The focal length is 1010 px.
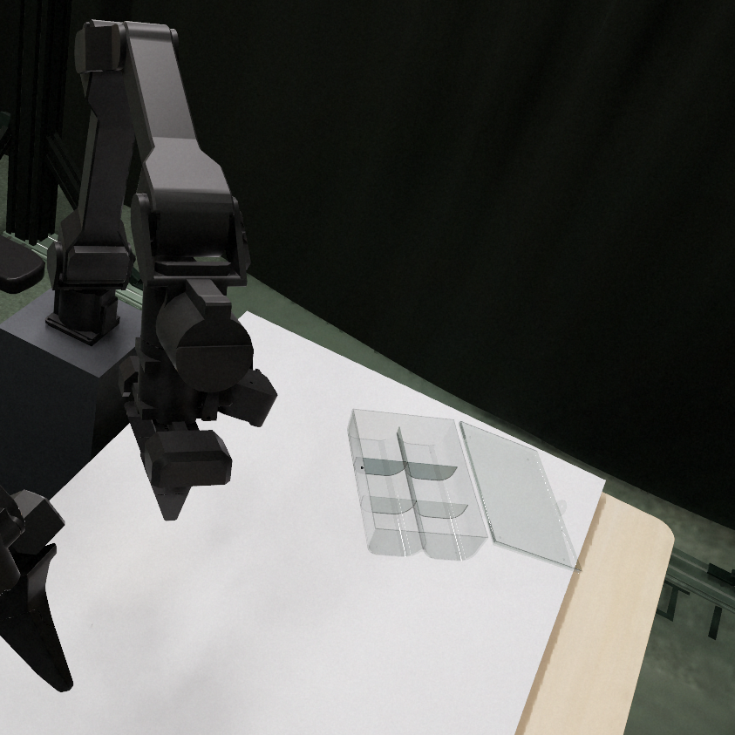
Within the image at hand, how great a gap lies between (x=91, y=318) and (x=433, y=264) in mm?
1166

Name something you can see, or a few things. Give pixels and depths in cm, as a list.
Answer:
- clear divided plastic box [405, 496]: 109.6 cm

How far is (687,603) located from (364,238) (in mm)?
1029

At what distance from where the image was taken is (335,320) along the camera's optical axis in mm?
2428

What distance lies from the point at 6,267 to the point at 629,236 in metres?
1.182

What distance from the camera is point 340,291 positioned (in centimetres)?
238.0

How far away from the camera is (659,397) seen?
7.017 feet

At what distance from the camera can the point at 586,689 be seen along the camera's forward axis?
39.09 inches

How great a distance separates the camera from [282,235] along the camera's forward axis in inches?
94.70

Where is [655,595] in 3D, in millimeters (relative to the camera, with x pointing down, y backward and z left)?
(254, -1121, -319)

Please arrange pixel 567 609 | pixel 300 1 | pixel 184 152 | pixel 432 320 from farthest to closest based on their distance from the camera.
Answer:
1. pixel 432 320
2. pixel 300 1
3. pixel 567 609
4. pixel 184 152

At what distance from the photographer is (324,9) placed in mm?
2104

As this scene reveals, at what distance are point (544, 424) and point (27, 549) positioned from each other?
1.867 m

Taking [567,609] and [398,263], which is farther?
[398,263]

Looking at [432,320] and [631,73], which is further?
[432,320]

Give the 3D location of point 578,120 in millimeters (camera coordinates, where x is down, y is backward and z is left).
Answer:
(-456, -1936, -391)

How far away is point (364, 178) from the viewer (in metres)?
2.219

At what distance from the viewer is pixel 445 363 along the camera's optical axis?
7.623ft
